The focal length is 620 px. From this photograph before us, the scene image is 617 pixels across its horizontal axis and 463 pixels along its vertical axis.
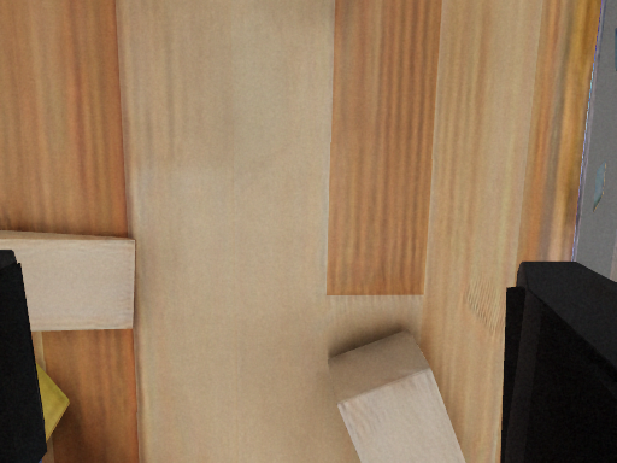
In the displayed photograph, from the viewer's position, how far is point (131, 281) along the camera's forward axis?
0.627 ft

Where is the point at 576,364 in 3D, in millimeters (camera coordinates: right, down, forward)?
(21, 10, 49)

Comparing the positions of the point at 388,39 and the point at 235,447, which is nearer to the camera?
the point at 388,39

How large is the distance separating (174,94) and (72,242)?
5.3cm

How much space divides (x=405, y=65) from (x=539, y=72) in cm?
4.1

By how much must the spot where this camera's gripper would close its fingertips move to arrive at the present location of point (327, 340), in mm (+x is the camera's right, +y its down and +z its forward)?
(11, 21, 129)

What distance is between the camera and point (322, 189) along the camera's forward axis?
0.19 metres

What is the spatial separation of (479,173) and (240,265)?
7.9 centimetres

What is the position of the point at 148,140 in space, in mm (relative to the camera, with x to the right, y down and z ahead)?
(-47, -27, 184)

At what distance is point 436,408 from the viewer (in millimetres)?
179

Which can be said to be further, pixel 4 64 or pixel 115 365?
pixel 115 365

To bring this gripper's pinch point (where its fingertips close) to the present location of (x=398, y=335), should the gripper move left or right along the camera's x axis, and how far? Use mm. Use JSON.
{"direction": "right", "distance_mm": 34}

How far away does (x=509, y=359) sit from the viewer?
0.222ft

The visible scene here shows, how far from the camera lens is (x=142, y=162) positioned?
0.19 metres

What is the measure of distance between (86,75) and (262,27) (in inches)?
2.05

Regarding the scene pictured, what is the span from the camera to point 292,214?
0.19 meters

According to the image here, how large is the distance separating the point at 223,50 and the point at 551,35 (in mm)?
96

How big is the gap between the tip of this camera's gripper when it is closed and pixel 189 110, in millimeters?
123

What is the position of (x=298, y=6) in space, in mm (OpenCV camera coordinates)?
(-3, -64, 178)

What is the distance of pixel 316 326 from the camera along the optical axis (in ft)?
0.66

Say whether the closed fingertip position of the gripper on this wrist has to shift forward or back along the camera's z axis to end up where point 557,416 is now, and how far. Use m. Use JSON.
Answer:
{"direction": "back", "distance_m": 0.022}

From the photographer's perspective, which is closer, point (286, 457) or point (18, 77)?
point (18, 77)

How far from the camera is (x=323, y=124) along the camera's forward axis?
0.612 feet

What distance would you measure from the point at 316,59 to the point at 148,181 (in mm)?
61

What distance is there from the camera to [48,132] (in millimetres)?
182
